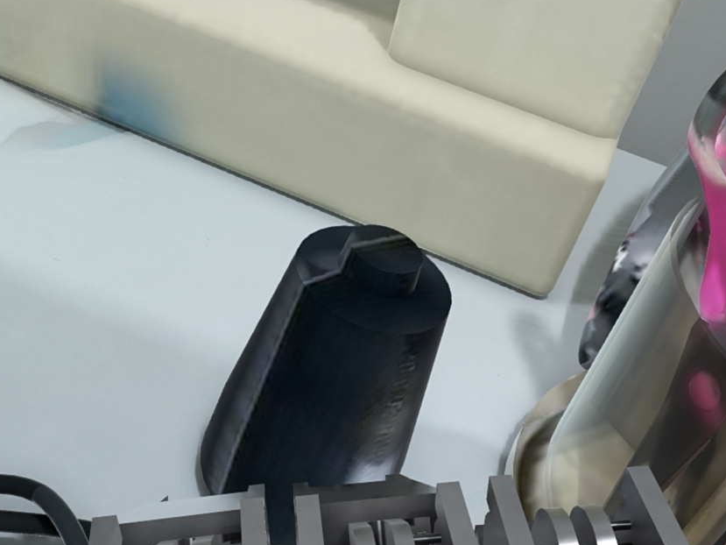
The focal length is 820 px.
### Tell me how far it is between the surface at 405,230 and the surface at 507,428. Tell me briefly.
The distance is about 4.7 in.

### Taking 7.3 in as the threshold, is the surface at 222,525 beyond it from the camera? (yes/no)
No.

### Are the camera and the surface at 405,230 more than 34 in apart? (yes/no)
No.

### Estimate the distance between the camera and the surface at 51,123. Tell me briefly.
It's roughly 17.0 in from the lens.

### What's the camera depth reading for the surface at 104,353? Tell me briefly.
12.6 in.

